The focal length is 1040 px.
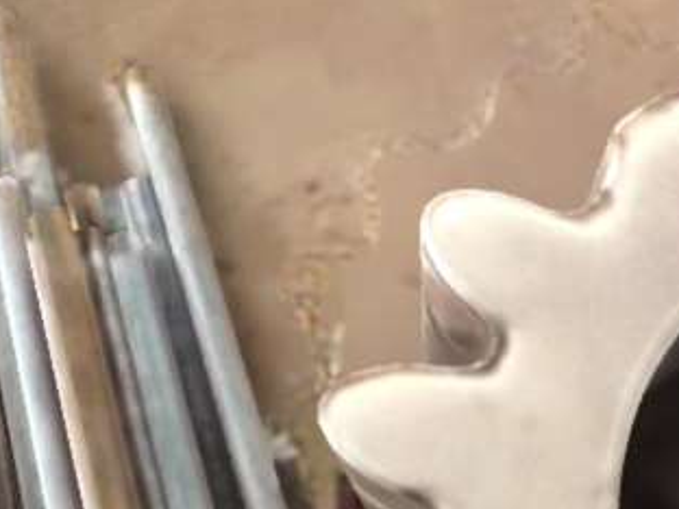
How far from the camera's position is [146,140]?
1.071 ft

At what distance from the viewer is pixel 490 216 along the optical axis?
19.1 centimetres

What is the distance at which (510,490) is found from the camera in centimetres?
17.5

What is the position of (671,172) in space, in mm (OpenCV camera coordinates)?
(62, -15, 191)

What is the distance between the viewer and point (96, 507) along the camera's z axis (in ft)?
0.89

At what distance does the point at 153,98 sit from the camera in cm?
33.0

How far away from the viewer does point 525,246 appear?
0.620 ft

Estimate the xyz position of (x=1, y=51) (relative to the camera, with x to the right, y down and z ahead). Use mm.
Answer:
(-106, -64, 339)

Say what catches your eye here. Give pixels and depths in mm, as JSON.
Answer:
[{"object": "large gear", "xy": [499, 457], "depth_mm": 177}]

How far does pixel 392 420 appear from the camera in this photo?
180mm

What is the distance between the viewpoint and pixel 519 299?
0.609 feet

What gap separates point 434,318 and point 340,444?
5.2cm

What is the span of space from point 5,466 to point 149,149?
0.10 m

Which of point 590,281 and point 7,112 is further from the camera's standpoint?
point 7,112

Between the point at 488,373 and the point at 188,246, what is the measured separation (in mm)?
151

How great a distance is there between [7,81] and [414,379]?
0.678 feet
